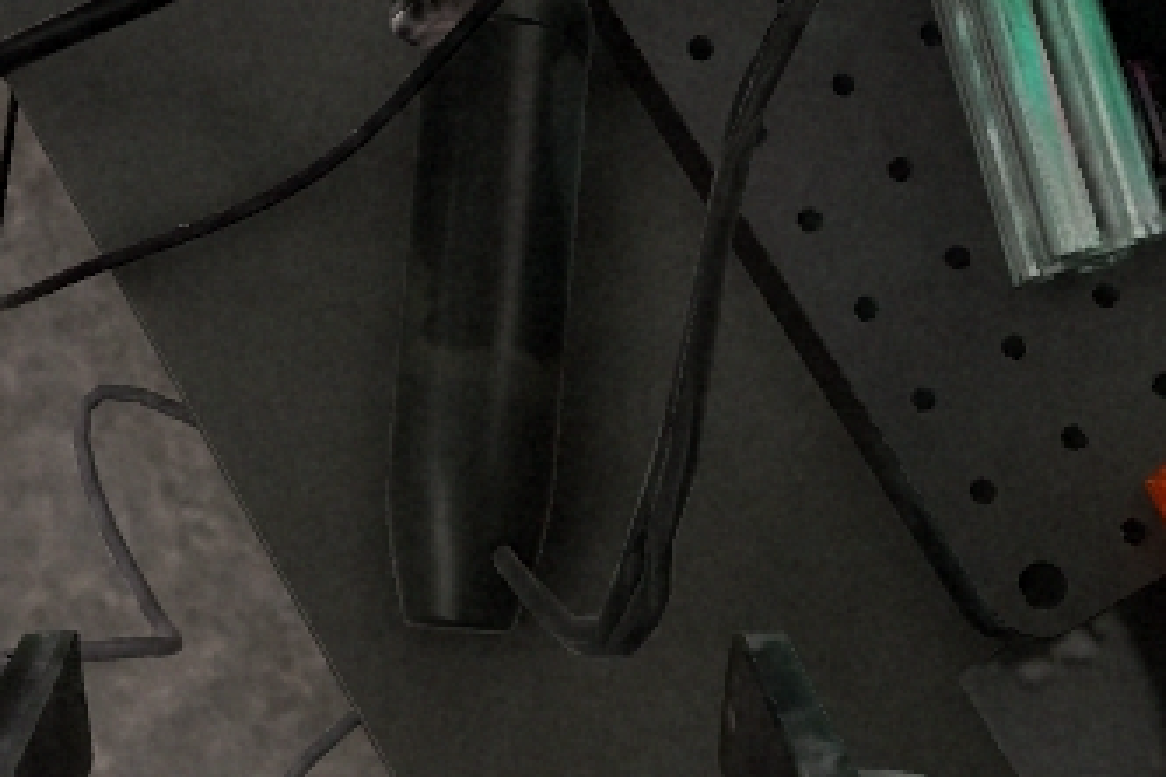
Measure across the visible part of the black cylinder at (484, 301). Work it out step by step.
Real size ≈ 3.7 cm
Opposite edges: (402, 294), (566, 308)
Size in the image = √((566 - 402)² + (308 - 294)²) = 165 px
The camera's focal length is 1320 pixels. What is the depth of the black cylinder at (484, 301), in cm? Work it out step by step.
Depth = focal length · real size / size in the image = 1320 · 3.7 / 165 = 29.6 cm
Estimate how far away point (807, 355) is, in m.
0.324
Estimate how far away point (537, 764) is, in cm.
31.6
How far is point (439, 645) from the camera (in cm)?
32.0
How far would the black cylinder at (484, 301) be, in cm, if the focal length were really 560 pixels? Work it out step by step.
Depth = focal length · real size / size in the image = 560 · 3.7 / 165 = 12.6 cm
